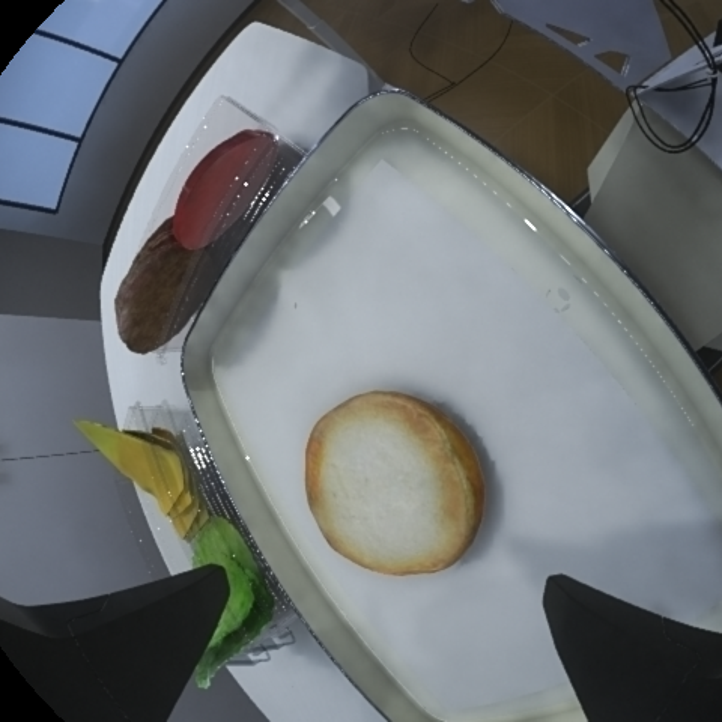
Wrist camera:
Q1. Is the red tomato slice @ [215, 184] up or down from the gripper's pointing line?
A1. Move up.

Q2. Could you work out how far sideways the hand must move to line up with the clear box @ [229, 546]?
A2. Close to 10.7 cm to the left.

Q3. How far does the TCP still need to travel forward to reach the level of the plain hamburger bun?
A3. 7.5 cm in the pointing direction.

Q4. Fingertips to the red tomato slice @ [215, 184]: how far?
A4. Estimated at 20.6 cm.

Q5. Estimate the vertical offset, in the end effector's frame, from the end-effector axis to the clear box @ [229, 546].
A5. Move the gripper 5.6 cm down.

